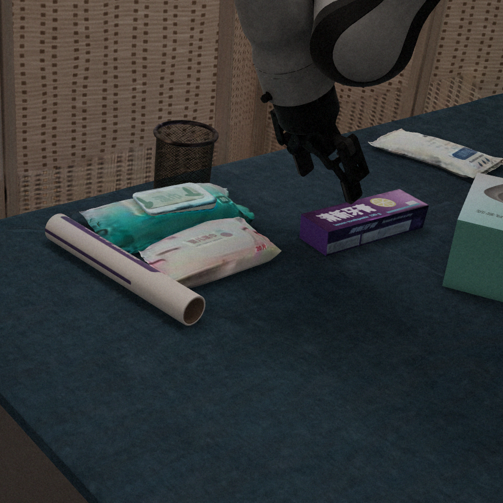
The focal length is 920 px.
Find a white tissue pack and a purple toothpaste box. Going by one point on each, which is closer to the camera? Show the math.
White tissue pack: at (429, 147), depth: about 149.6 cm
Purple toothpaste box: at (370, 215), depth: about 122.3 cm
Comparison: 122.3 < 149.6
Closer: purple toothpaste box
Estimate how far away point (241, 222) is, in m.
1.208
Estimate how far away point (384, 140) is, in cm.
152.6
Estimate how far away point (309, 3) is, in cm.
96.7
